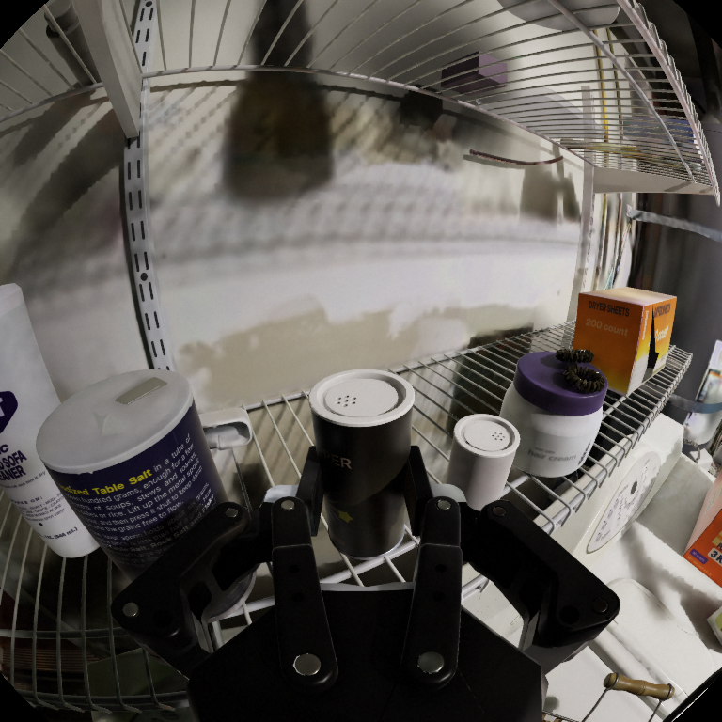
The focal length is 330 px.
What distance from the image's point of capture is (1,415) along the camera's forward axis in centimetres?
10.7

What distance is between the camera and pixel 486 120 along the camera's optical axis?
400 millimetres

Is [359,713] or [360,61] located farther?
[360,61]

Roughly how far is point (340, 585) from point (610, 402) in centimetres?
171.7

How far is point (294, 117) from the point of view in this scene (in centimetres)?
29.4

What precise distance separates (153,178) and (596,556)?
843 mm

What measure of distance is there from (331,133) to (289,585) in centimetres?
40.9

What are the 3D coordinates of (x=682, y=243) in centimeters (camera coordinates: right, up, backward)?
(97.1, 35.7, -60.7)

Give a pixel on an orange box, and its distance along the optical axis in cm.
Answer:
(628, 351), 32.3 cm

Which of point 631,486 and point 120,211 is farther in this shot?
point 631,486

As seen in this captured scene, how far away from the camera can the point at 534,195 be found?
50.8cm

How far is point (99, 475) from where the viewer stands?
8.8 centimetres

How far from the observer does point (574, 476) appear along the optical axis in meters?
1.18

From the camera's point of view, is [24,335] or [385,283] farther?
[385,283]

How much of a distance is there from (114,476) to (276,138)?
353mm

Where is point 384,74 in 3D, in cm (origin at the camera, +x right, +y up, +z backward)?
(3.1, 36.8, -30.9)

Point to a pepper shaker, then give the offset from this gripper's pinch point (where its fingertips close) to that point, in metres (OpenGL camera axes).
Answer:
[358,431], offset (-0.002, 0.022, 0.036)

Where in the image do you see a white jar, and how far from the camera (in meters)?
(557, 447), 0.234 meters

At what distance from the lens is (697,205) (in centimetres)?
51.2

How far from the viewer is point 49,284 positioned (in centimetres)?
23.4
